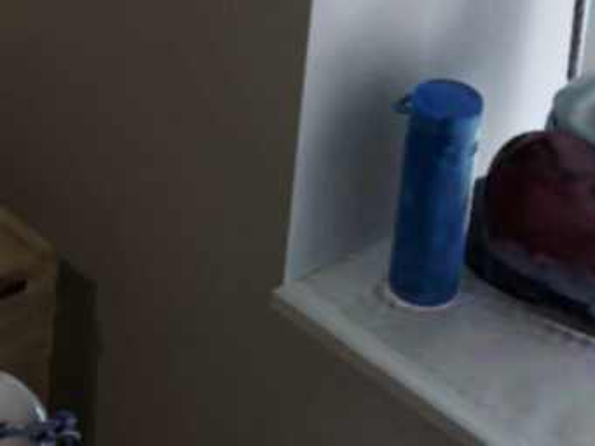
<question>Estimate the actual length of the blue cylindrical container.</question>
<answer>Best guess, 0.8 feet.</answer>
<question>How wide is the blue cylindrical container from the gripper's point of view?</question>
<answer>Probably around 0.2 feet.</answer>
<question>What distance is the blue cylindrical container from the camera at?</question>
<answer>That's 11.4 feet.</answer>
